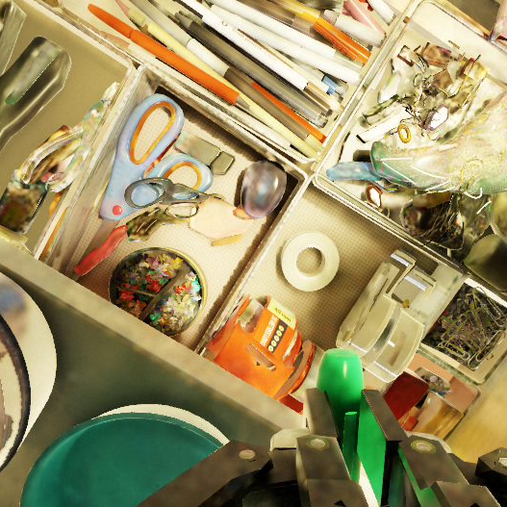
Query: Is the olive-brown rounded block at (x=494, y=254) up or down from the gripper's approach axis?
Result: up
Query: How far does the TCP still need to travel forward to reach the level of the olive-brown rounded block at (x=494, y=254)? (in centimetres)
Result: 23.1
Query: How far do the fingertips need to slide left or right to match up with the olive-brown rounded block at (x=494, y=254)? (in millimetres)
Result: 164 to the right
